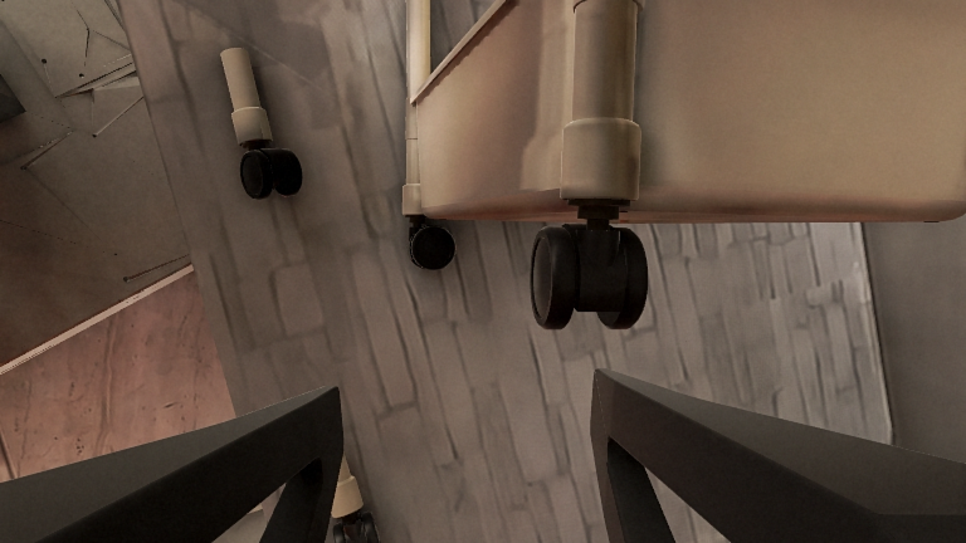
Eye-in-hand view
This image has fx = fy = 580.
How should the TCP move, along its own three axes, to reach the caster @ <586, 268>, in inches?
1.2 to the right, 0.5 up, 1.8 forward
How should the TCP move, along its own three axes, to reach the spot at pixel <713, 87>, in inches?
2.7 to the right, 2.2 up, 2.9 forward
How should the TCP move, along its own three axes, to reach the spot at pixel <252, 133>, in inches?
5.3 to the left, 1.0 up, 10.3 forward
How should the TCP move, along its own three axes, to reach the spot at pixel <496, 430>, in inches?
0.5 to the right, 7.3 down, 10.5 forward
